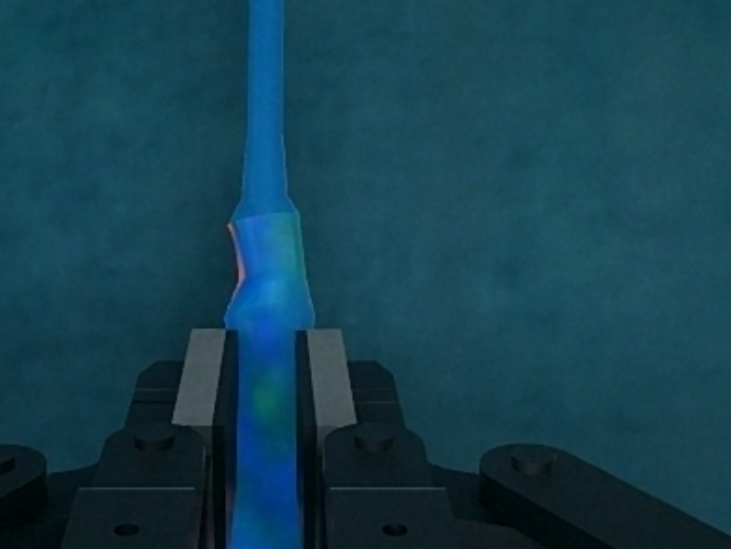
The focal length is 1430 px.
Please tell me the depth of the spot at (131, 206) as seen from the camera. (Unit: cm) Number only.
Answer:
25.0
Tell me if the spot at (92, 534) is nearer to the camera than 6 cm. (Y/N)
Answer:
N
When you look at this photo, can you tell me which of the two, the spot at (452, 391) or the spot at (433, 523), is positioned farther away from the camera that took it?
Answer:
spot at (452, 391)
Under 11 cm from the camera, the spot at (405, 391)? (Y/N)
Answer:
N
Along the viewing direction, how far away is the spot at (627, 353) (cm)? Number only.
Answer:
25.1
